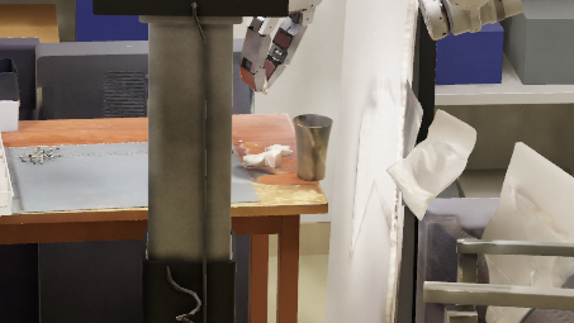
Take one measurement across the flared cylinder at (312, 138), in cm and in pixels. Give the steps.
True size ≈ 11.4 cm
Endpoints: (312, 114), (312, 180)
Apparent size = 180 - 114 = 66 px
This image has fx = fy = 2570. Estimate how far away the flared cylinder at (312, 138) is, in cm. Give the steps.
Depth = focal length * true size / apparent size = 2570 * 11.4 / 66 = 443.9 cm
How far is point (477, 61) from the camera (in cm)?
545.8
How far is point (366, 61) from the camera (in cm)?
493.6
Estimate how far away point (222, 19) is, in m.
3.734
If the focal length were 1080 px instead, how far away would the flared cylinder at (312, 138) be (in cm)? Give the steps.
Depth = focal length * true size / apparent size = 1080 * 11.4 / 66 = 186.5 cm
